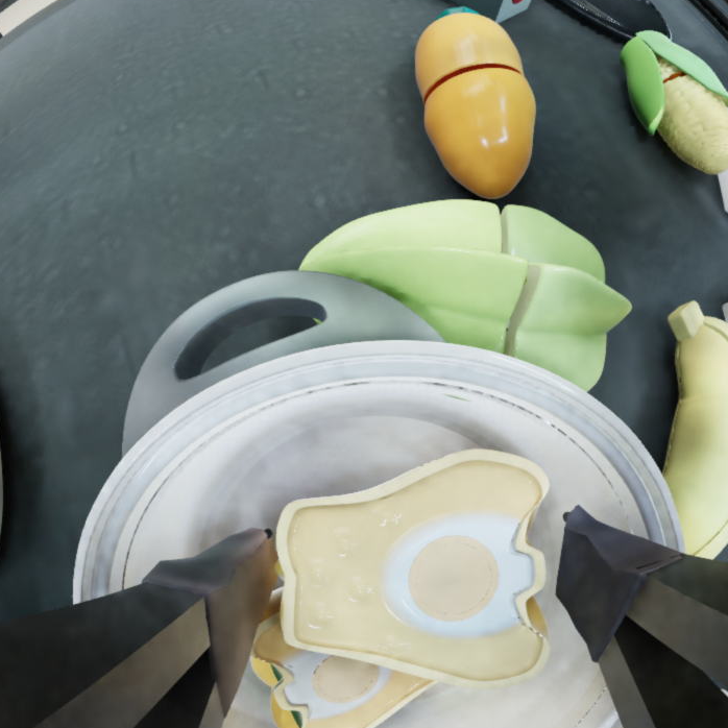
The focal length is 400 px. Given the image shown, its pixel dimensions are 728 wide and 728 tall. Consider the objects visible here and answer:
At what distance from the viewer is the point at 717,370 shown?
86 millimetres

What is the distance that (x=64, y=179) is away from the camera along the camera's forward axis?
0.117 meters

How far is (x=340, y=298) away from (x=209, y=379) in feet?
0.085

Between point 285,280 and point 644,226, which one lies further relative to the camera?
point 644,226

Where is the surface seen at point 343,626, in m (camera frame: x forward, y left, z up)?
(0.063, 0.004, -0.049)

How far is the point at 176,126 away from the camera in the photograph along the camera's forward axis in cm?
12.1

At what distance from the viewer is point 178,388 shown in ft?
0.203

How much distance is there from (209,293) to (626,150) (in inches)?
6.93

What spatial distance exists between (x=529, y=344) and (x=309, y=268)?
0.049 meters

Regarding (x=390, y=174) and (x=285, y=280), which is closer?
(x=285, y=280)

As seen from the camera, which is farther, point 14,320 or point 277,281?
point 14,320

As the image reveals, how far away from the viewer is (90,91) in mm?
124

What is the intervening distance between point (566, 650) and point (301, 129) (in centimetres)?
18.3

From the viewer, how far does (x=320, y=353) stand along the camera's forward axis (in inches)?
2.14

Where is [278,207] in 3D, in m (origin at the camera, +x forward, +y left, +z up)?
(0.117, 0.027, 0.050)

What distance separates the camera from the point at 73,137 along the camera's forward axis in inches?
4.72

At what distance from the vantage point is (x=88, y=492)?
10.3cm

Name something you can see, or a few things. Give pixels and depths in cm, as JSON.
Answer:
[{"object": "yellow banana", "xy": [703, 455], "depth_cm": 8.4}]
